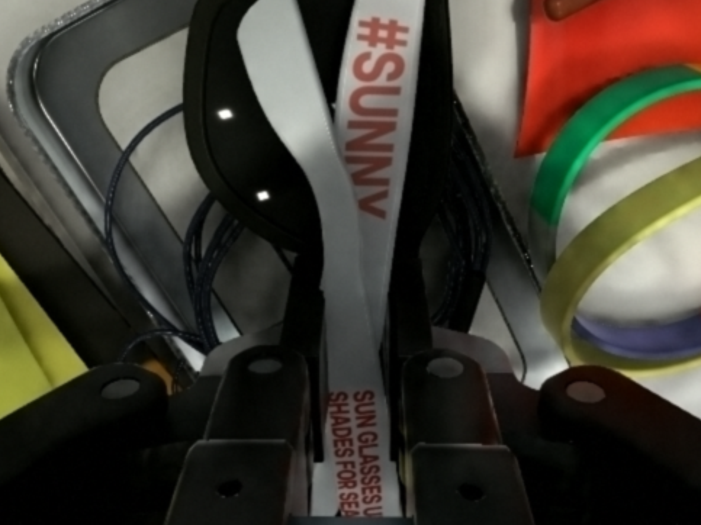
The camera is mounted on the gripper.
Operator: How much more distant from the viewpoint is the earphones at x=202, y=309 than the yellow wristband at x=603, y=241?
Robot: around 33 mm
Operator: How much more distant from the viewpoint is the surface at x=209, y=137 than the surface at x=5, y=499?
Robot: around 57 mm
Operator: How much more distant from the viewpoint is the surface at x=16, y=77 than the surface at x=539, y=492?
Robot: around 54 mm
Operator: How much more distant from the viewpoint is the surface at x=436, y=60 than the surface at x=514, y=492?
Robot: around 55 mm
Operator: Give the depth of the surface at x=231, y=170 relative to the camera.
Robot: around 149 mm
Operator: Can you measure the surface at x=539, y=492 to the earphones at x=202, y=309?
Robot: around 93 mm
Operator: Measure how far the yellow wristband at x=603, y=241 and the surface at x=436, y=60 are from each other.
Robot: around 46 mm
